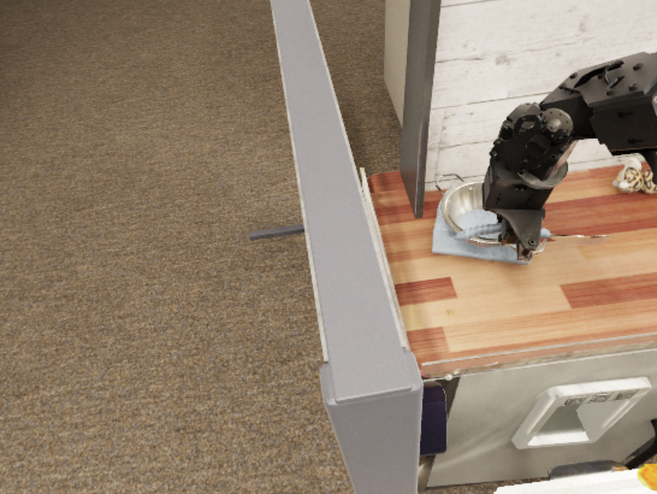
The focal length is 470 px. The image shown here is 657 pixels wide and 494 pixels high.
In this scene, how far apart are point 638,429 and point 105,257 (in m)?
1.237

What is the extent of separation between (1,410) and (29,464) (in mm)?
162

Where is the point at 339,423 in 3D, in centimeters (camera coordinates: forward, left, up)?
(19.8, -0.5, -7.5)

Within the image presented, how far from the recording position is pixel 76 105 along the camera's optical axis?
5.984 feet

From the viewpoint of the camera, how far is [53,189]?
4.902ft

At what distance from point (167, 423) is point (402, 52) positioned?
1137 millimetres

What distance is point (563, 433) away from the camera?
662mm

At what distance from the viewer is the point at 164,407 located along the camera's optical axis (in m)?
0.986

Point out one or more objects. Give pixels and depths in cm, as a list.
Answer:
- silver metal pot (460, 199): 56.1 cm
- spoon (574, 241): 43.7 cm

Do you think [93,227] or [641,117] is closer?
[641,117]

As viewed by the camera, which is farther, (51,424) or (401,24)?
(401,24)

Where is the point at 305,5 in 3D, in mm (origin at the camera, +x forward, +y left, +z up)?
(415, 21, 208)

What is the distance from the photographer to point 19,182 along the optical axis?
1.532 m

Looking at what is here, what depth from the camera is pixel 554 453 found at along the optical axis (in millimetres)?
729

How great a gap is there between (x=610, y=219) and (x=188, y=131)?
4.634ft

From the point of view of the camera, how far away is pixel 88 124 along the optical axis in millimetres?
1728

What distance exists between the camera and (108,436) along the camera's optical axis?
0.951 metres
